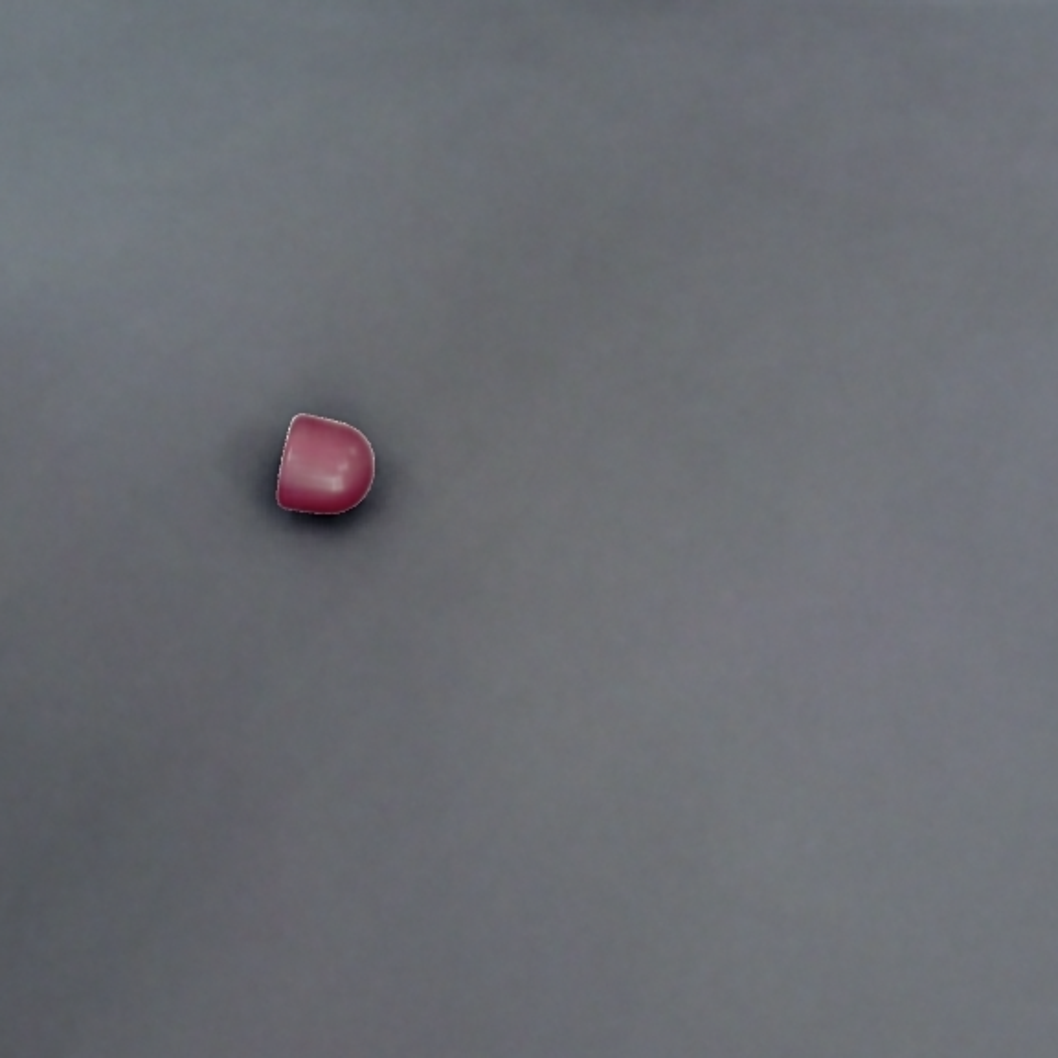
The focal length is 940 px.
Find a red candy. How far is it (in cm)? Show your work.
Location: (329, 472)
Edges: (318, 514), (336, 420)
Size in pixels = √((336 − 318)² + (514 − 420)²) = 96 px
Real size ≈ 1.2 cm
Depth = focal length × real size / size in pixels = 940 × 1.2 / 96 = 11.8 cm
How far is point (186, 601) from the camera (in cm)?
11.8
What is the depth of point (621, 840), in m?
0.102
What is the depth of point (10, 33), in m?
0.206
